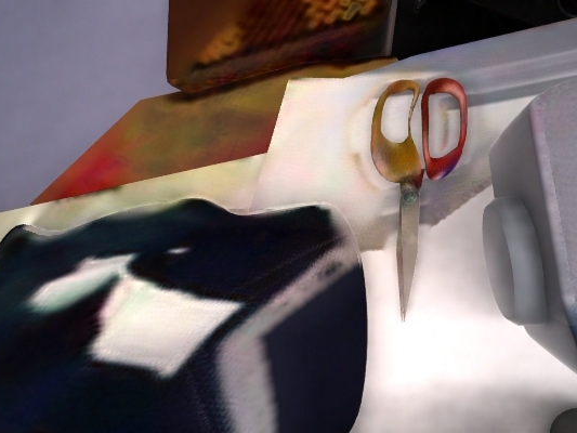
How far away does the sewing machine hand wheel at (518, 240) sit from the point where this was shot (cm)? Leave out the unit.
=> 22.2
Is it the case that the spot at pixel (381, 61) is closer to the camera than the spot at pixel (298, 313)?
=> no
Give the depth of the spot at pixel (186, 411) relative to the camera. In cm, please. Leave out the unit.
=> 39.5
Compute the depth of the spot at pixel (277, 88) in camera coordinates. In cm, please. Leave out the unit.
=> 77.1
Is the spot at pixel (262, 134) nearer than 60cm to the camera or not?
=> no
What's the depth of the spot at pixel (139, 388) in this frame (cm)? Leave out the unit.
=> 42.7
